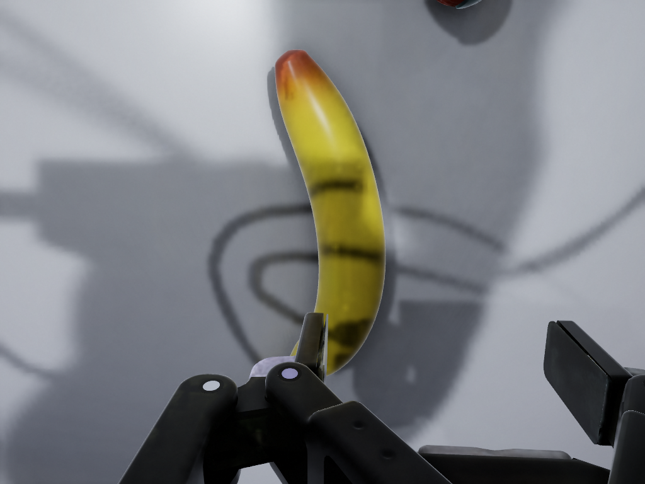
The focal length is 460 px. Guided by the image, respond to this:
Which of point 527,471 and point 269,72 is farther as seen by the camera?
point 269,72

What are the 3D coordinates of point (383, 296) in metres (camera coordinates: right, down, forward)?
(0.038, 0.033, 0.282)

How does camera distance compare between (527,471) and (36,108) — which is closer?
(527,471)

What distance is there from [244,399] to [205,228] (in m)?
0.142

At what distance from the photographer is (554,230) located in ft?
0.981

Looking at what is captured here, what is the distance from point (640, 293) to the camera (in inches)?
13.24

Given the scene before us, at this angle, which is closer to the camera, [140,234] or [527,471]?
[527,471]

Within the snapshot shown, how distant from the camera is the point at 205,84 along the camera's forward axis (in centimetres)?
22.0

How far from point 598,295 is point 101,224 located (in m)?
0.324

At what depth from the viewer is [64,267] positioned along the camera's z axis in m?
0.230

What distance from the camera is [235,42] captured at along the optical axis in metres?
0.218

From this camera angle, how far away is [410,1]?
23.2cm

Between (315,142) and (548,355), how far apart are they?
0.415ft

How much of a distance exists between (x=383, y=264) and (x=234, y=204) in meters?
0.084

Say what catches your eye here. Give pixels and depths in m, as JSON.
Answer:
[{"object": "yellow banana", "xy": [343, 219], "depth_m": 0.220}]

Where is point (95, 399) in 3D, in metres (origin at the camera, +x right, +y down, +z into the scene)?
(-0.126, 0.087, 0.256)

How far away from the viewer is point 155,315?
0.249m

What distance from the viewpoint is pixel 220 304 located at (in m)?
0.257
